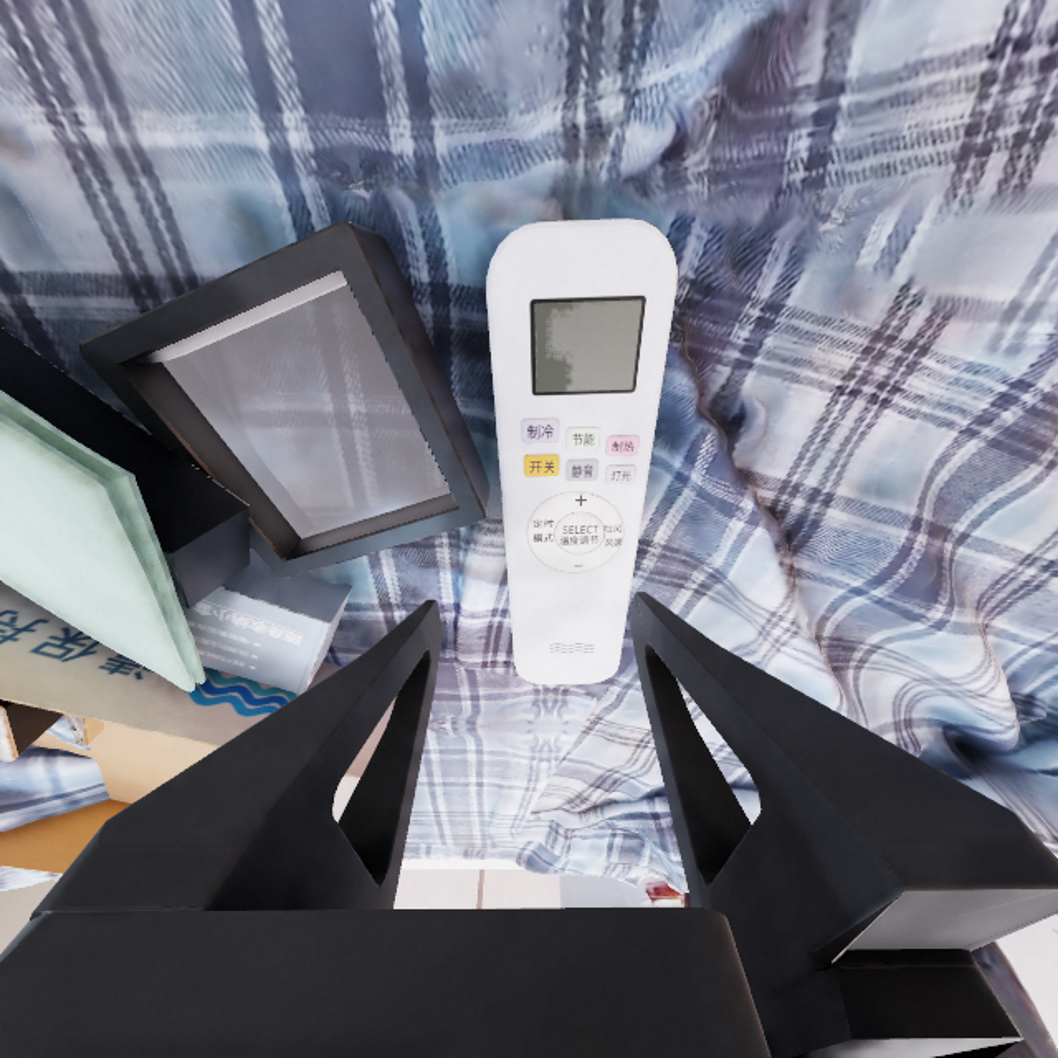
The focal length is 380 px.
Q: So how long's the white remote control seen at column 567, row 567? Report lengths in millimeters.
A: 145
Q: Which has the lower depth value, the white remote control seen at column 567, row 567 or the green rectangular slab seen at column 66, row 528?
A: green rectangular slab
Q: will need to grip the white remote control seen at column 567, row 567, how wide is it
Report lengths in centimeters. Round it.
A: 4
